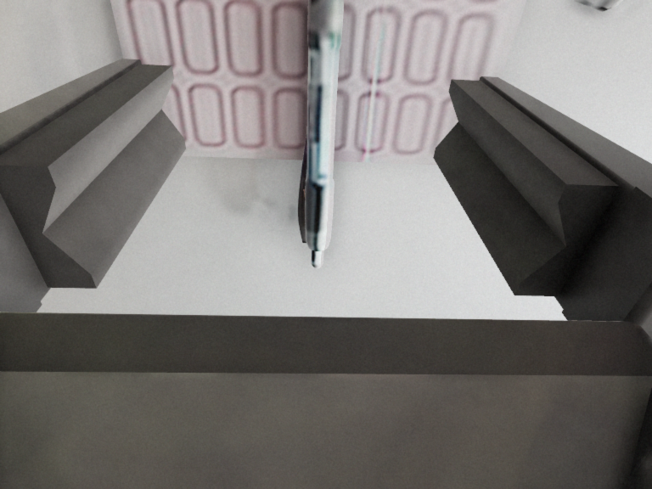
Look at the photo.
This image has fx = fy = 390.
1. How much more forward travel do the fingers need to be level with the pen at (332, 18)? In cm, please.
~1.5 centimetres
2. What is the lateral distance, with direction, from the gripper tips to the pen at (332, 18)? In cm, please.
right: 0.6 centimetres
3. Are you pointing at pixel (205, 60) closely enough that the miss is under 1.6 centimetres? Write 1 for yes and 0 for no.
0
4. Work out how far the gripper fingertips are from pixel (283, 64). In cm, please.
~2.8 centimetres
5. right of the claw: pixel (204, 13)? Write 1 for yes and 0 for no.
0
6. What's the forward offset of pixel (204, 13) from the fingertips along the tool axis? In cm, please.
~2.6 centimetres
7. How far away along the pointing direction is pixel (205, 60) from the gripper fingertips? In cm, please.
~2.6 centimetres
